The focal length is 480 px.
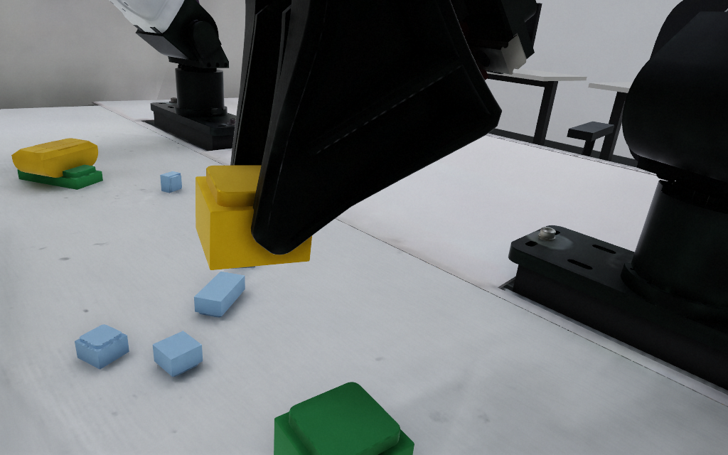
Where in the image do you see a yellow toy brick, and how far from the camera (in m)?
(45, 156), 0.417 m

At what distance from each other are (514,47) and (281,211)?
0.269 ft

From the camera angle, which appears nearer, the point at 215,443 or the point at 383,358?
the point at 215,443

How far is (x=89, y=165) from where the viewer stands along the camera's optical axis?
46.4cm

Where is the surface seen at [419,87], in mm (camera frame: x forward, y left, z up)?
(128, -15, 37)

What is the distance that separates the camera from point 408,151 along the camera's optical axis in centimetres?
14.7

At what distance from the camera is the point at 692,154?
232 mm

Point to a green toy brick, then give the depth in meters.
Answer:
[82, 178], 0.438 meters

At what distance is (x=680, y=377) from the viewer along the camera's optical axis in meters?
0.252

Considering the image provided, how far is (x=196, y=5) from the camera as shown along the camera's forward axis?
0.594 meters

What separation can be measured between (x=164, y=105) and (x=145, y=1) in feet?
0.601

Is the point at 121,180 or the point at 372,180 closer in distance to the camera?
the point at 372,180

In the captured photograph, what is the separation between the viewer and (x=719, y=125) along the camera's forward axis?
21.3 centimetres

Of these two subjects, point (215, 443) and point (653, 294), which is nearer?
point (215, 443)

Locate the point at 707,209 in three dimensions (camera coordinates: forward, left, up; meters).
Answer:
(0.243, -0.173, 0.009)

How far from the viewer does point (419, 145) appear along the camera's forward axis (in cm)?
14.6

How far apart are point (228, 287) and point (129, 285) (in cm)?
6.6

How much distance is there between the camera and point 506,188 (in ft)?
1.818

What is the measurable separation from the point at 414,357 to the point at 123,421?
0.135m

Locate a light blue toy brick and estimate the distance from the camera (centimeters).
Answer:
(94,346), 22.0 centimeters
